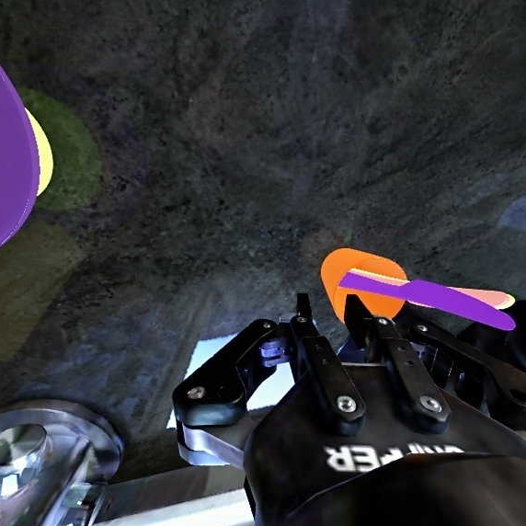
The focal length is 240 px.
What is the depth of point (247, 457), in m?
0.06
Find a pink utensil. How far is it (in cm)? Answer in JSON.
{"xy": [496, 296], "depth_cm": 17.1}
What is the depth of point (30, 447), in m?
0.26
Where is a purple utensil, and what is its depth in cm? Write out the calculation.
Position in the image: (453, 303)
Endpoints: (427, 305), (432, 283)
Size in the image = sqrt((432 - 427)^2 + (305 - 283)^2) = 23 px
True size ≈ 2.0 cm
Depth = focal length * true size / size in the image = 240 * 2.0 / 23 = 20.9 cm
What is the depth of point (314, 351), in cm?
9.2
